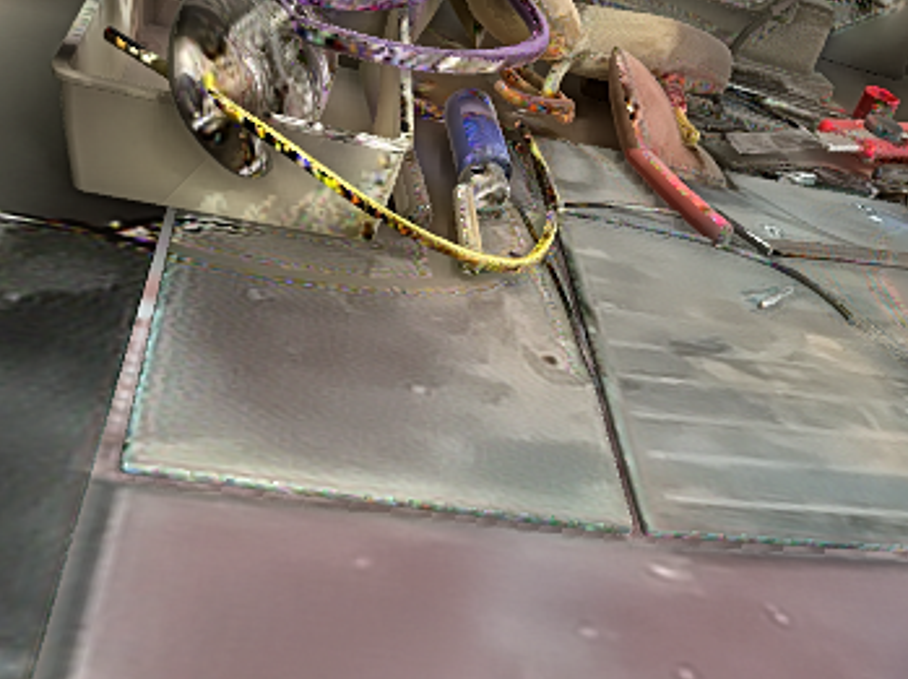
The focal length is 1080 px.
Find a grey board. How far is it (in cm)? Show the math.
Position in the image: (472, 396)
Endpoints: (148, 335), (595, 389)
Size in the image = √((595 - 148)² + (389 - 335)²) = 450 px
Physical size ≈ 14.8 cm
Distance = focal length · physical size / size in the image = 1080 · 14.8 / 450 = 35.5 cm
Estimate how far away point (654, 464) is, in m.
0.360
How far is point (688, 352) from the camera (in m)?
0.419
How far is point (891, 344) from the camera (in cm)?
47.1
